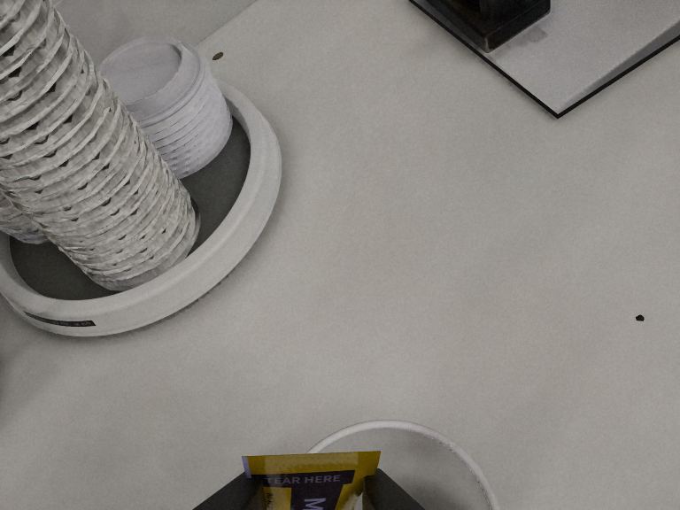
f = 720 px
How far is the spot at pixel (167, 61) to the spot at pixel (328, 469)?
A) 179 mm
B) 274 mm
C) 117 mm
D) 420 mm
D

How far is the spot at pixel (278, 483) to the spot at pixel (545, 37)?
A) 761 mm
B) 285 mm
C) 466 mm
C

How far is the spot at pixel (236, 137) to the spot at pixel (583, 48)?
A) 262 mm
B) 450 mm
A

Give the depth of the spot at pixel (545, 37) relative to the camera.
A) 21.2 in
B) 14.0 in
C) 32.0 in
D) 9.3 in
A

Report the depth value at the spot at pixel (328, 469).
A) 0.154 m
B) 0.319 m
A

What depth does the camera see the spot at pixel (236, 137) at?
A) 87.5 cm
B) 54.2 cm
B

